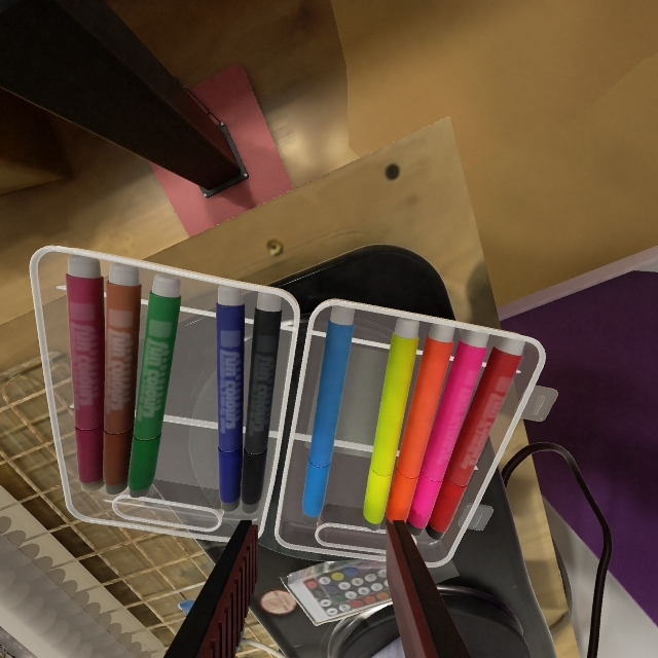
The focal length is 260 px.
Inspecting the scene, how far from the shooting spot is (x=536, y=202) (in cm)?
105.2

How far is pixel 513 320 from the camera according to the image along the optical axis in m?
1.052

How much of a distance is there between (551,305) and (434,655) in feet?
4.301

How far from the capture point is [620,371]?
63.7 centimetres

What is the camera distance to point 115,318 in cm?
10.6

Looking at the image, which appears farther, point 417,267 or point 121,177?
point 121,177

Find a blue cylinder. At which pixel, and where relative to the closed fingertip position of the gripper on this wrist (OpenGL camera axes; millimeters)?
(320, 481), offset (-2, 13, -24)

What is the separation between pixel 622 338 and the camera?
2.395 ft

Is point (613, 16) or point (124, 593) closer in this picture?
point (124, 593)

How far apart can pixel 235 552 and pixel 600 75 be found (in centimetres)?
164.5

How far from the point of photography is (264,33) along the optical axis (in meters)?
0.898

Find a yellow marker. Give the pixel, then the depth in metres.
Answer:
[385,445], 0.124 metres

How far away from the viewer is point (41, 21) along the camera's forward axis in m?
0.318

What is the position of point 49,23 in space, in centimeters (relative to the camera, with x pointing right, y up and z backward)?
(-34.8, 38.1, -32.3)

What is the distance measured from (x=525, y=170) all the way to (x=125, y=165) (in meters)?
1.566

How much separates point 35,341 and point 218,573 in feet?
0.707

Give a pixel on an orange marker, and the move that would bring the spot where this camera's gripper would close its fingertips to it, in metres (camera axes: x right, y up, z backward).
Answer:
(431, 352), offset (0.047, 0.079, -0.006)

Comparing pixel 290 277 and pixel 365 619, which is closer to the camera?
pixel 290 277

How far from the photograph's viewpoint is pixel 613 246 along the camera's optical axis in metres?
1.102

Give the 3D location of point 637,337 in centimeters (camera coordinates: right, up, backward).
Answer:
(84.7, -2.4, -71.1)

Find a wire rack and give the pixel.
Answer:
[10,463]
